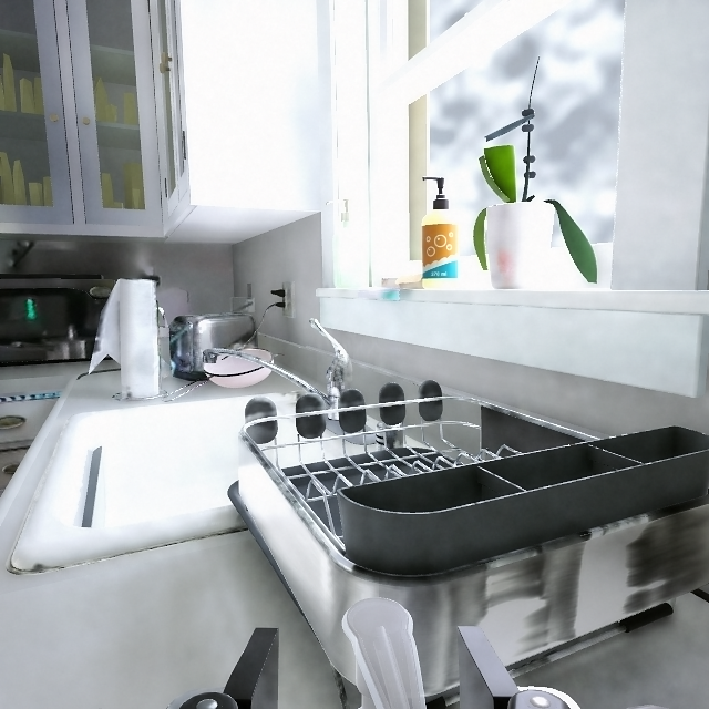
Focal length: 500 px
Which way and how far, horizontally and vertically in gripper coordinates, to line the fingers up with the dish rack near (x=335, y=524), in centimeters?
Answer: The gripper should go 2.4 centimeters to the left and 3.9 centimeters down.
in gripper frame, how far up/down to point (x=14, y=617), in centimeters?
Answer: In the end effector's frame, the vertical correction needed to align with point (x=14, y=617) is 9.3 centimeters down.
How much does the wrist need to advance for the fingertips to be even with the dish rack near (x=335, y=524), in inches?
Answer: About 15.4 inches.
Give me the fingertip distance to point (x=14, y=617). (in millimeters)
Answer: It's 415 millimeters.
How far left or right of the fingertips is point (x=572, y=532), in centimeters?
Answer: Maybe 12.8 centimeters to the right.
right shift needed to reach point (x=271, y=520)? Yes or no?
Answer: No
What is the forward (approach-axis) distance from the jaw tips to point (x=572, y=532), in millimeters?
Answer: 162 millimeters.
